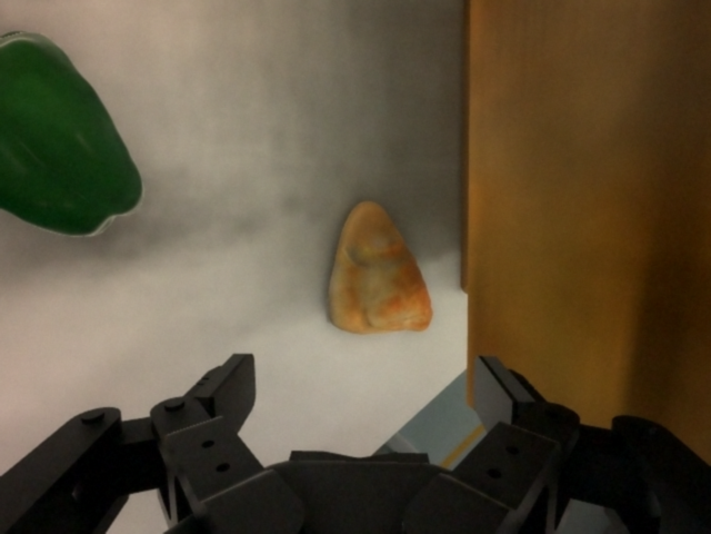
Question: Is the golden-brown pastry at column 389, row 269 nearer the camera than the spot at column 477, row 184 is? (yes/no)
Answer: No.

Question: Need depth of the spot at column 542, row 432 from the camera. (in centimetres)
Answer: 8.8 cm.

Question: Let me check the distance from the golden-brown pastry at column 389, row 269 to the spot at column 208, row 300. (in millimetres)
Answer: 151 mm.

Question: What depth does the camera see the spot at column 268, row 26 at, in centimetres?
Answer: 26.1 cm.

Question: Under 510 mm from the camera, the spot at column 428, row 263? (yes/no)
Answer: Yes.

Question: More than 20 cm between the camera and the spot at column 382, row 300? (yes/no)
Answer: Yes.

